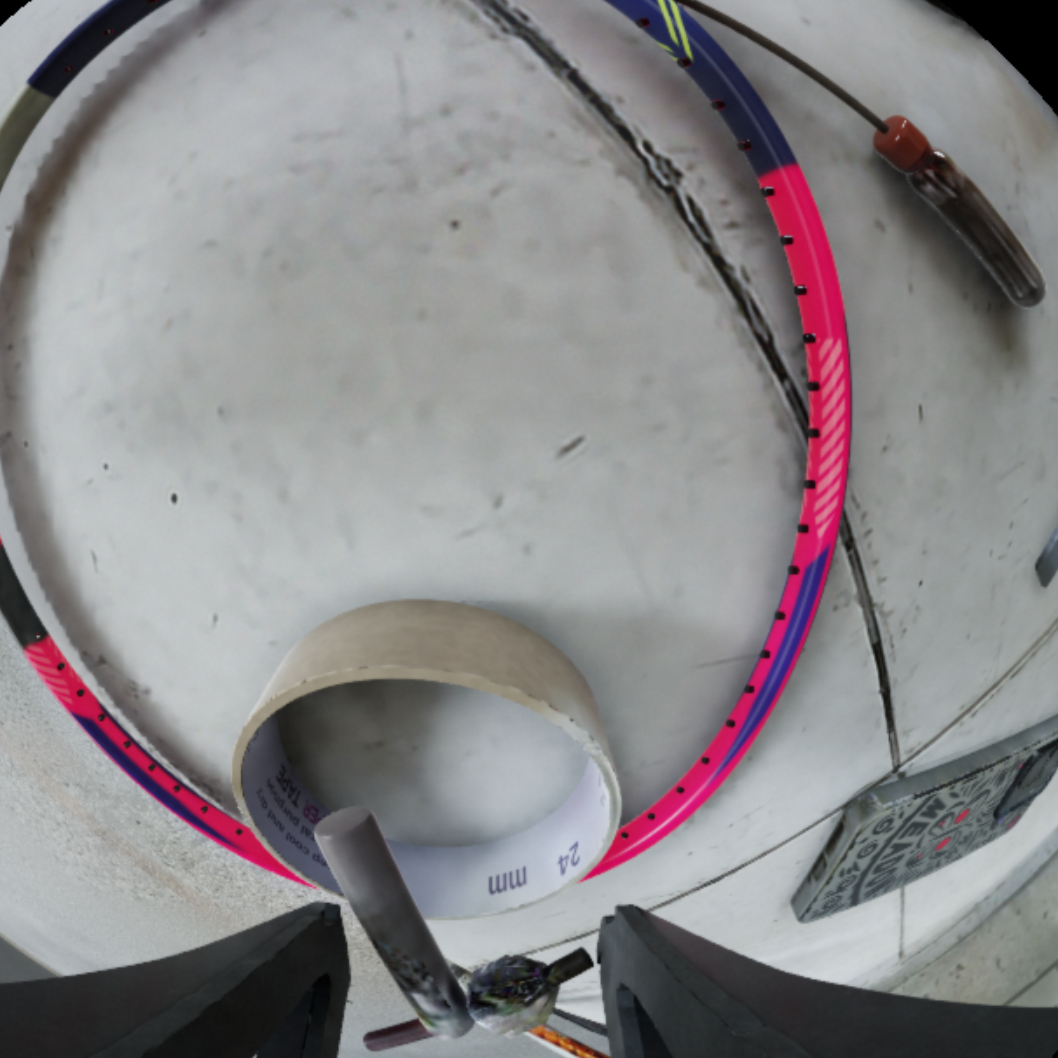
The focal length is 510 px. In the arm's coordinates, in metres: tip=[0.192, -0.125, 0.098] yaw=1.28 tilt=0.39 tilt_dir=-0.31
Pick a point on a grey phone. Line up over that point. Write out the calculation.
Grey phone: pixel (845, 872)
Where the gripper would land: (479, 726)
Offset right in the picture ≈ 0.134 m
Offset up in the picture ≈ -0.074 m
Picture right, in the arm's axes = (cos(yaw), sin(yaw)) = (cos(1.28), sin(1.28)) = (0.287, 0.958)
Picture up, in the arm's axes = (-sin(yaw), cos(yaw)) = (-0.958, 0.287)
Move = offset right * picture right + offset up * picture up = 0.134 * (0.287, 0.958) + (-0.074) * (-0.958, 0.287) = (0.109, 0.107) m
New position = tip + move = (0.192, -0.125) + (0.109, 0.107) = (0.301, -0.018) m
Length of the move = sqrt(0.109^2 + 0.107^2) = 0.153 m
Lined up already (within 0.02 m)? 0.153 >= 0.02, so no
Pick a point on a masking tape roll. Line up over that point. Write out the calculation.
Masking tape roll: pixel (505, 866)
Where the gripper would land: (479, 726)
Offset right in the picture ≈ 0.008 m
Offset up in the picture ≈ -0.043 m
Picture right, in the arm's axes = (cos(yaw), sin(yaw)) = (cos(1.28), sin(1.28)) = (0.287, 0.958)
Picture up, in the arm's axes = (-sin(yaw), cos(yaw)) = (-0.958, 0.287)
Move = offset right * picture right + offset up * picture up = 0.008 * (0.287, 0.958) + (-0.043) * (-0.958, 0.287) = (0.043, -0.005) m
New position = tip + move = (0.192, -0.125) + (0.043, -0.005) = (0.235, -0.130) m
Length of the move = sqrt(0.043^2 + (-0.005)^2) = 0.043 m
Lined up already (within 0.02 m)? 0.043 >= 0.02, so no
